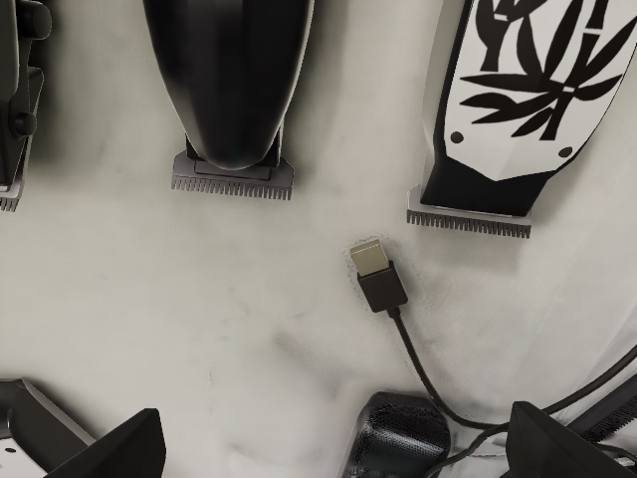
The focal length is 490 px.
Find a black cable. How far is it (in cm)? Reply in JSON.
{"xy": [375, 285], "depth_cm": 19.2}
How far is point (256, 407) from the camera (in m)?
0.246
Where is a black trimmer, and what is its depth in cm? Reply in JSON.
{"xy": [263, 48], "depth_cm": 12.1}
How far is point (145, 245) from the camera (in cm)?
19.3
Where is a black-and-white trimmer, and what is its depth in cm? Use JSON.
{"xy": [508, 123], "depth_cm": 12.6}
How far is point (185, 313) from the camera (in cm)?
21.2
